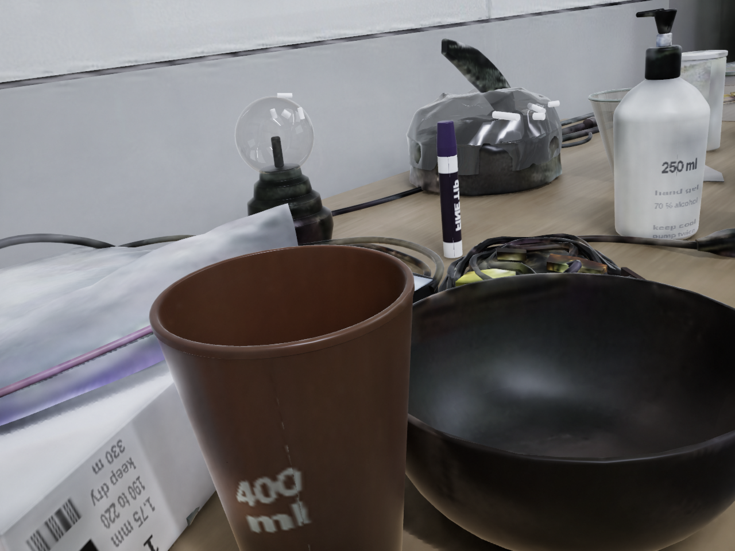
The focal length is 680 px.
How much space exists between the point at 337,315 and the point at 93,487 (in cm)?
11.2

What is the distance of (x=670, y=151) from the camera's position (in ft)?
1.85

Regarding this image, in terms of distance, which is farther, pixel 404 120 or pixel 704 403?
pixel 404 120

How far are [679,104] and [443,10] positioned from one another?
0.56 m

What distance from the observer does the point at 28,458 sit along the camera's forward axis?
25.6 cm

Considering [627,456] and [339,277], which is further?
[339,277]

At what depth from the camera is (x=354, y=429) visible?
205mm

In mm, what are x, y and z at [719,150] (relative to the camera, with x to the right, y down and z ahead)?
(466, -166, 904)

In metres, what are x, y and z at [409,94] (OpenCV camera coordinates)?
(0.062, -0.268, 1.013)

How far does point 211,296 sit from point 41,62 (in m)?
0.51

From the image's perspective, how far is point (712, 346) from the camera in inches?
12.65

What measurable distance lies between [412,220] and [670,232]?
0.870 ft

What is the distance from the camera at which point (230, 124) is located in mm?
804

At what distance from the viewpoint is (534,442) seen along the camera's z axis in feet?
1.12

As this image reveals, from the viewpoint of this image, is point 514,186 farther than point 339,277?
Yes

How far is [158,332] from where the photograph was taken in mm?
202

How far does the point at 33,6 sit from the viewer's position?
631 mm
